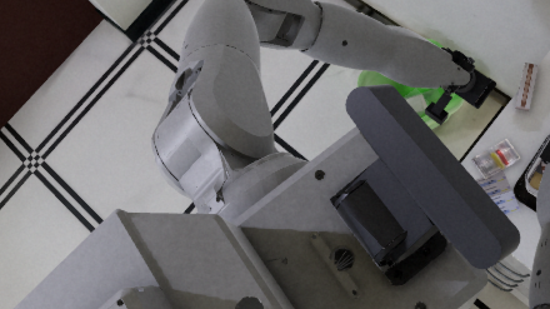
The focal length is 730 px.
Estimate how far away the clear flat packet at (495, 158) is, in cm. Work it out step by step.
Real size: about 9.2 cm
Edge pixels: (478, 169), (513, 148)
Apparent size = sqrt((513 - 478)^2 + (169 - 148)^2) = 41 px
Distance = focal length * real size / apparent size = 730 * 9.2 / 41 = 163.8 cm
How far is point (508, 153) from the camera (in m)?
1.657
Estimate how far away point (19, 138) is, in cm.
265.5
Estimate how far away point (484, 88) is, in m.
1.500
